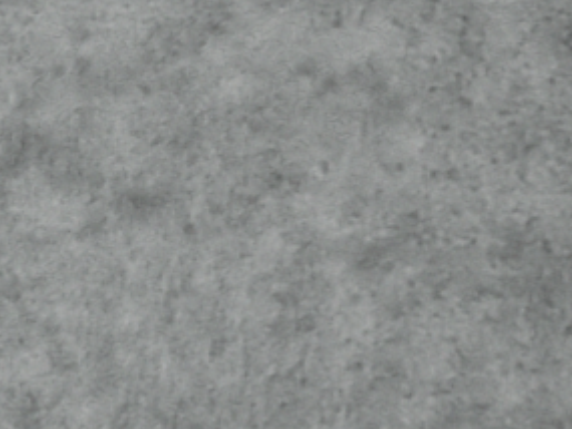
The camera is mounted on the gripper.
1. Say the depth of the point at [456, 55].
15.5in
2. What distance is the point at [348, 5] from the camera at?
15.7in
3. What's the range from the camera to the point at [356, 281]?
15.1in
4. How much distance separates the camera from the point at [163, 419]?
15.0in
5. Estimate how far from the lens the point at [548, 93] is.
15.4in
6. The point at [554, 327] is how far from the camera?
14.9in
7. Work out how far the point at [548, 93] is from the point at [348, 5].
2.0in
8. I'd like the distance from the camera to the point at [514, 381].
14.8in
